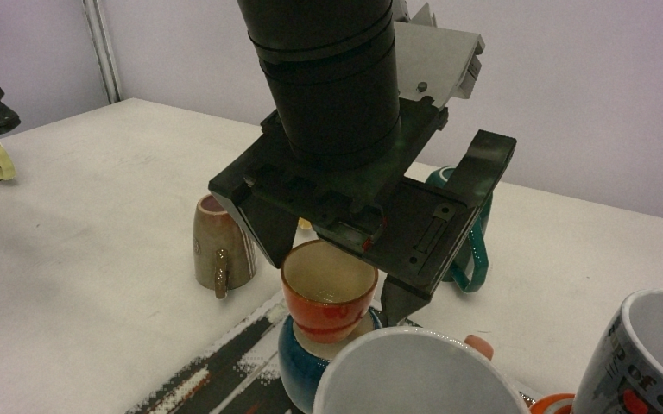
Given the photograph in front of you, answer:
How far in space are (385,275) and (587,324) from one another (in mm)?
211

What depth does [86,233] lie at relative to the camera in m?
0.461

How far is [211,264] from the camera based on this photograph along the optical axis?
0.378m

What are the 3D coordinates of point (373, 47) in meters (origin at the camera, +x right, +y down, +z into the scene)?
(0.015, -0.058, 0.139)

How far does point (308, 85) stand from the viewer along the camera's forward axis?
14.2 cm

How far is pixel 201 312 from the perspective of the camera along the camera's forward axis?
14.60 inches

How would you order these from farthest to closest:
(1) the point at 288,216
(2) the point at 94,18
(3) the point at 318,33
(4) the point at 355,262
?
(2) the point at 94,18 → (4) the point at 355,262 → (1) the point at 288,216 → (3) the point at 318,33

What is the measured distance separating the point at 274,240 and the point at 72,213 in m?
0.382

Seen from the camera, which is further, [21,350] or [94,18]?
[94,18]

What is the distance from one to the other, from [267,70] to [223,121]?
0.695m

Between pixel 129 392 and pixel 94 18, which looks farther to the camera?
pixel 94 18

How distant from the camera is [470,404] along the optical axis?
147mm

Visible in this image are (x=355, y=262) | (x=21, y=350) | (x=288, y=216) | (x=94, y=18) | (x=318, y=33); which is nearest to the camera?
(x=318, y=33)

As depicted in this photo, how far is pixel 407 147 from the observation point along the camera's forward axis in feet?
0.584

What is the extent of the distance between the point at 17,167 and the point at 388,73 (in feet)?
2.174

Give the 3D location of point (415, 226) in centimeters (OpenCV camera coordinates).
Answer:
(3.8, 0.9, 17.2)

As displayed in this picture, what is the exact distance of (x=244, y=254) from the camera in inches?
15.30

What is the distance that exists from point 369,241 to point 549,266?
39.6 centimetres

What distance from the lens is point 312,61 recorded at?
0.457 feet

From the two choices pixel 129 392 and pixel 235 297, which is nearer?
pixel 129 392

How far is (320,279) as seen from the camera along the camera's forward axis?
294 millimetres

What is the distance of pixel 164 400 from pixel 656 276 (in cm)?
55.6

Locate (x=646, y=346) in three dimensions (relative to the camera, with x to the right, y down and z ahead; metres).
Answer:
(0.158, 0.070, 0.190)
